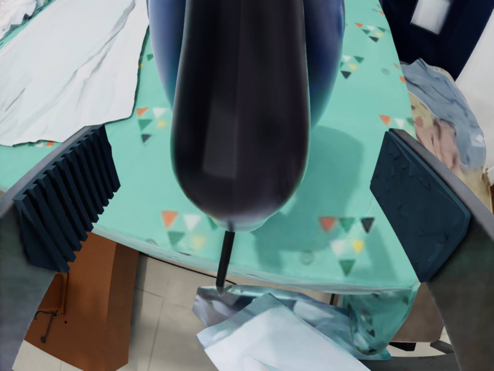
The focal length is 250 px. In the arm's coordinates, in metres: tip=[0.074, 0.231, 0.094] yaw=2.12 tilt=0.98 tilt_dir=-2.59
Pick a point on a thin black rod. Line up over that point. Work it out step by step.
Thin black rod: pixel (227, 246)
Going straight down, the gripper lands at: (244, 227)
Gap right in the image ≈ -0.015 m
Gap up in the image ≈ -0.007 m
Image right, in the arm's axes = (cos(yaw), sin(yaw)) = (cos(2.12), sin(2.12)) = (-0.522, 0.853)
Image up, in the arm's axes = (-sin(yaw), cos(yaw)) = (-0.853, -0.522)
Move = gap right * image right + gap up * image up = -0.015 * (-0.522, 0.853) + (-0.007) * (-0.853, -0.522) = (0.014, -0.009) m
New position = tip + move = (0.074, 0.231) + (0.014, -0.009) = (0.088, 0.222) m
Length of the move = sqrt(0.014^2 + (-0.009)^2) = 0.017 m
Lined up to begin with (within 0.02 m)? 0.017 < 0.02, so yes
